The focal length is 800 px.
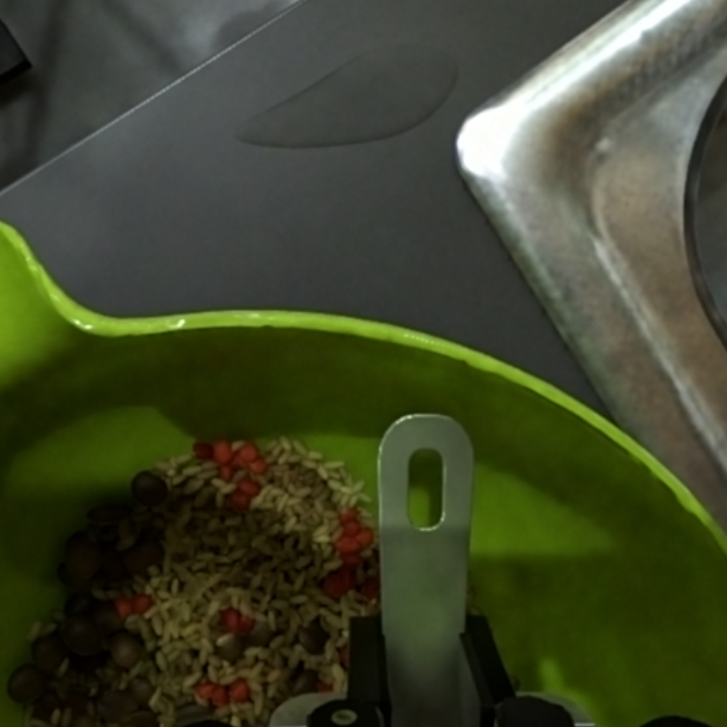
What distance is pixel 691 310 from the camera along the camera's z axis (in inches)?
8.58

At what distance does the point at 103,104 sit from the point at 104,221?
2.974 ft

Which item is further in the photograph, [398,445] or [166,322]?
[398,445]

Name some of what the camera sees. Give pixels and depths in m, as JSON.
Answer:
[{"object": "grain mix", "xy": [277, 657], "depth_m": 0.201}]

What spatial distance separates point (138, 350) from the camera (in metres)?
0.144

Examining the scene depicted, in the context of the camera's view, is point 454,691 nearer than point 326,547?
Yes

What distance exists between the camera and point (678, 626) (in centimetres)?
16.4

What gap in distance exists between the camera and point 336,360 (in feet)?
0.534

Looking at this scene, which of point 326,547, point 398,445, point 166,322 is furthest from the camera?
point 326,547

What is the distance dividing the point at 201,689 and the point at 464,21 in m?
0.183

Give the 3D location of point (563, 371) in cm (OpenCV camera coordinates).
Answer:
(5.5, 0.2, 21.9)

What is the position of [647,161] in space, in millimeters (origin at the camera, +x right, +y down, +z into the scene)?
(77, -55, 214)

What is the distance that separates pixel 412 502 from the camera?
0.653 feet

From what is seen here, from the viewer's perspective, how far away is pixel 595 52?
0.678ft

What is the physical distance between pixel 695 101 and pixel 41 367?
0.588ft

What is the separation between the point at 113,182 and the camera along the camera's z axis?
0.662 ft

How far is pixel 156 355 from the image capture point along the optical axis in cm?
15.0

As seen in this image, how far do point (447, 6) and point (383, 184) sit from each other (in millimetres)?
50
